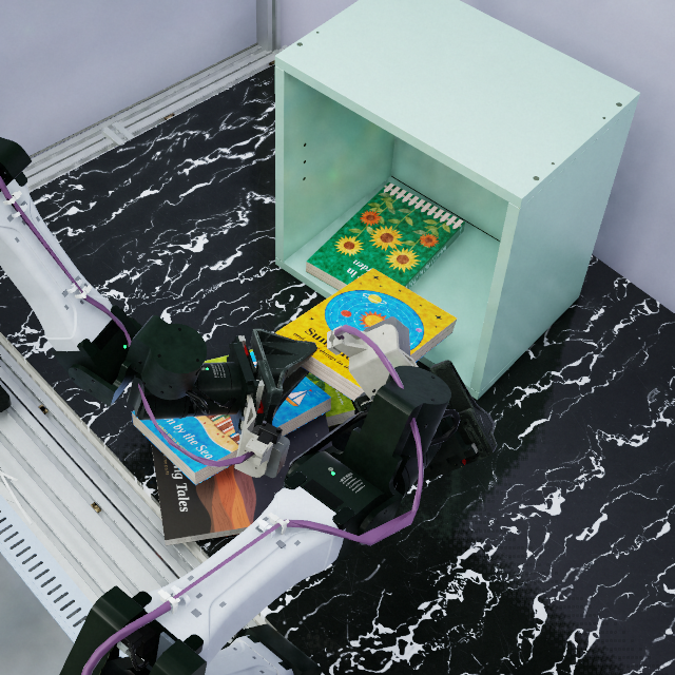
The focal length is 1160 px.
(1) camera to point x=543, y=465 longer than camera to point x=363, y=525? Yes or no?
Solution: Yes.
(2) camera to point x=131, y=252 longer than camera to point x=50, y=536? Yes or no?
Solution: Yes.
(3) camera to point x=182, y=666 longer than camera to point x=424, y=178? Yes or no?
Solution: No.
